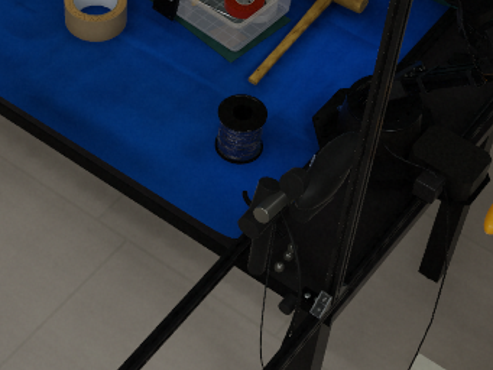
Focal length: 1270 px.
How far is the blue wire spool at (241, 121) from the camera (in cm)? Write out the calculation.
True span ≈ 11.7 cm
Edge pixels: (236, 164), (245, 94)
Span in the image = √((245 − 236)² + (164 − 94)²) = 71 px
Distance = focal length × true span ÷ span in the image = 1270 × 11.7 ÷ 71 = 209.3 cm
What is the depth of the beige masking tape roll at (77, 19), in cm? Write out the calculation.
True span ≈ 10.8 cm
Edge pixels: (65, 10), (126, 10)
Span in the image = 126 − 65 = 61 px
Distance = focal length × true span ÷ span in the image = 1270 × 10.8 ÷ 61 = 224.9 cm
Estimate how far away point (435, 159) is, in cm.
201.3
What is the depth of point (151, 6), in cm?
231.1
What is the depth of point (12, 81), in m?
2.181
